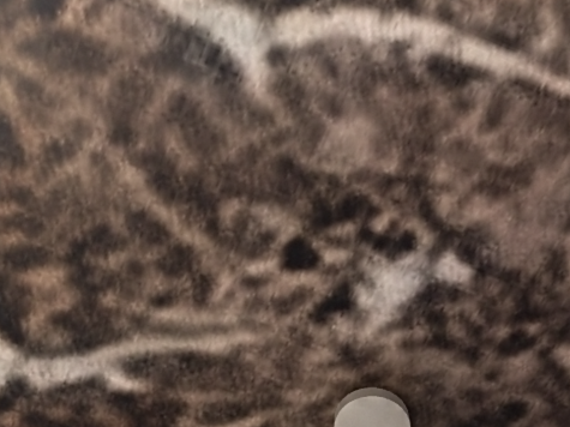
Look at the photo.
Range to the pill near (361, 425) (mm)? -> 132
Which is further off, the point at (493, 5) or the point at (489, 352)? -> point at (489, 352)
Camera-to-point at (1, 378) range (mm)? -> 135
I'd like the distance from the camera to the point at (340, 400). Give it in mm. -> 136
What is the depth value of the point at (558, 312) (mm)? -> 130
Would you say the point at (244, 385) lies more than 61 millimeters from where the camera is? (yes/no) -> Yes
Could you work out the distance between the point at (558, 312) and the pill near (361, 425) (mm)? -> 35
